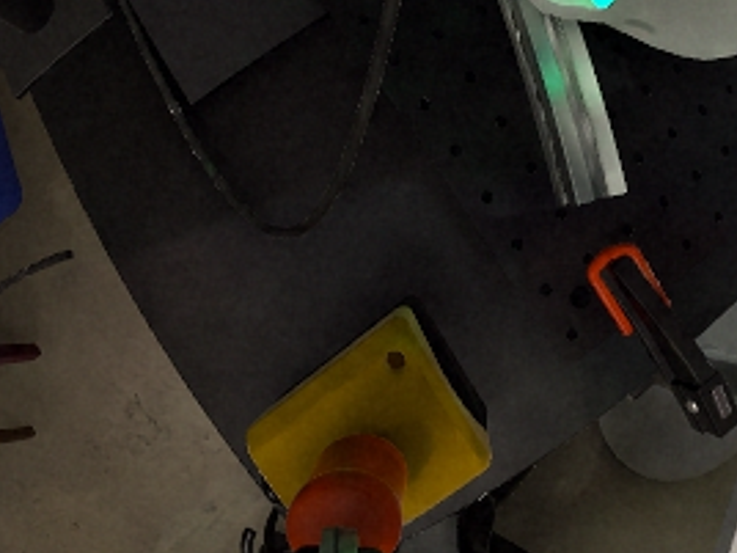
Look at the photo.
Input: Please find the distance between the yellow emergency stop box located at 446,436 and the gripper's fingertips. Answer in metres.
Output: roughly 0.063 m
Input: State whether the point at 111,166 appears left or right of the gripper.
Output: left
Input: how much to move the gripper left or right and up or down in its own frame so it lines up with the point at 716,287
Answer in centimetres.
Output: right by 19.4 cm; up by 3.9 cm
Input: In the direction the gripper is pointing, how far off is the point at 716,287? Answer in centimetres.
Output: roughly 11.7 cm
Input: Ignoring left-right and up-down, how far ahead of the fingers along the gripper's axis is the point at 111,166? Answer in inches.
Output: roughly 5.3 in
